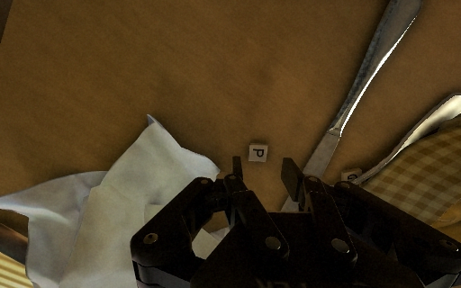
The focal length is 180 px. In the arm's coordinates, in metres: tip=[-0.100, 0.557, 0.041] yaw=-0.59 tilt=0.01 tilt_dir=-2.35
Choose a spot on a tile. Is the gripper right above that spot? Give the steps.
Tile: pixel (257, 152)
Spot straight below the gripper: (257, 156)
Offset right in the image ≈ -0.001 m
Offset up in the image ≈ 0.004 m
Image right, in the arm's axes = (cos(yaw), sin(yaw)) = (cos(-0.59), sin(-0.59)) = (0.831, -0.556)
Image up, in the arm's axes = (-sin(yaw), cos(yaw)) = (0.556, 0.831)
Move = offset right × image right + offset up × image up = -0.001 × (0.831, -0.556) + 0.004 × (0.556, 0.831) = (0.001, 0.004) m
Goal = tip + move = (-0.100, 0.557) + (0.001, 0.004) = (-0.099, 0.561) m
Distance to move = √(0.001² + 0.004²) = 0.004 m
Lined up (within 0.02 m)? 0.004 < 0.02, so yes
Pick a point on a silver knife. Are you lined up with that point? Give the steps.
Silver knife: pixel (406, 9)
Spot straight below the gripper: (257, 156)
Offset right in the image ≈ 0.105 m
Offset up in the image ≈ 0.131 m
Image right, in the arm's axes = (cos(yaw), sin(yaw)) = (cos(-0.59), sin(-0.59)) = (0.831, -0.556)
Image up, in the arm's axes = (-sin(yaw), cos(yaw)) = (0.556, 0.831)
Move = offset right × image right + offset up × image up = 0.105 × (0.831, -0.556) + 0.131 × (0.556, 0.831) = (0.160, 0.050) m
Goal = tip + move = (-0.100, 0.557) + (0.160, 0.050) = (0.060, 0.607) m
Distance to move = √(0.160² + 0.050²) = 0.168 m
Lined up (within 0.02 m)? 0.168 ≥ 0.02, so no
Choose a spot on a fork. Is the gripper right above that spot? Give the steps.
Fork: pixel (454, 101)
Spot straight below the gripper: (257, 156)
Offset right in the image ≈ 0.177 m
Offset up in the image ≈ 0.062 m
Image right, in the arm's axes = (cos(yaw), sin(yaw)) = (cos(-0.59), sin(-0.59)) = (0.831, -0.556)
Image up, in the arm's axes = (-sin(yaw), cos(yaw)) = (0.556, 0.831)
Move = offset right × image right + offset up × image up = 0.177 × (0.831, -0.556) + 0.062 × (0.556, 0.831) = (0.182, -0.047) m
Goal = tip + move = (-0.100, 0.557) + (0.182, -0.047) = (0.082, 0.510) m
Distance to move = √(0.182² + (-0.047)²) = 0.188 m
Lined up (within 0.02 m)? 0.188 ≥ 0.02, so no
